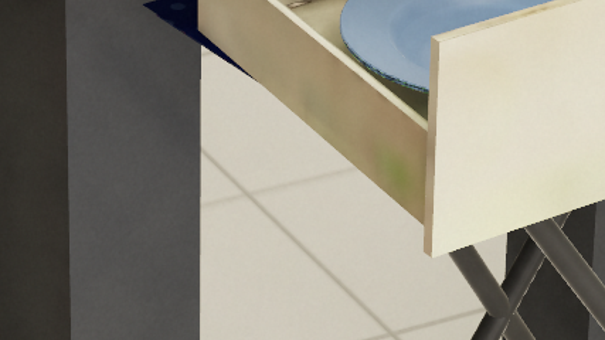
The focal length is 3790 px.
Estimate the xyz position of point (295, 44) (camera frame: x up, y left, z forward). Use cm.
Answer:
(10.1, 0.6, 303.8)

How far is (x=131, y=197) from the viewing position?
340.5cm

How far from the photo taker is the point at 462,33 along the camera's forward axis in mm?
2795

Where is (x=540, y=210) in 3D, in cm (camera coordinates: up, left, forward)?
(-3.1, -18.3, 291.7)

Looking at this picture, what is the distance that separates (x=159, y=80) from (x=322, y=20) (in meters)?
0.225

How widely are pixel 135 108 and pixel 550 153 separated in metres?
0.578

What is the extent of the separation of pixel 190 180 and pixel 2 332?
0.841 ft

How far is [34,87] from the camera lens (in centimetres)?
336.0

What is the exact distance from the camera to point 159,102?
3378 mm

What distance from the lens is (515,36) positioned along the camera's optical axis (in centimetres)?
282.3

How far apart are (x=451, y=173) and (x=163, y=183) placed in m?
0.623

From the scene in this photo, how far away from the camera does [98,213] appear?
3.390m

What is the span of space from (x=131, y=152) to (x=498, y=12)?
0.389 meters

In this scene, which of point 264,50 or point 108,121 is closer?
point 264,50

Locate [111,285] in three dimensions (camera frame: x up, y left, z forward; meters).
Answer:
(-0.105, 0.174, 3.435)

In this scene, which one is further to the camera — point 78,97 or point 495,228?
point 78,97

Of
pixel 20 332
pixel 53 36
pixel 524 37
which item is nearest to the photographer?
pixel 524 37

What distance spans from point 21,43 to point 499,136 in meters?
0.645

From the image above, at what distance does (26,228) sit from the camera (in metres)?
3.450

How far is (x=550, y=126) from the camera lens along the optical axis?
9.465 feet

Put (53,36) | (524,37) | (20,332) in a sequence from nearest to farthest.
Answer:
(524,37) < (53,36) < (20,332)

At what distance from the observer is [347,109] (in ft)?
9.781

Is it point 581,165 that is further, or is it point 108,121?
point 108,121
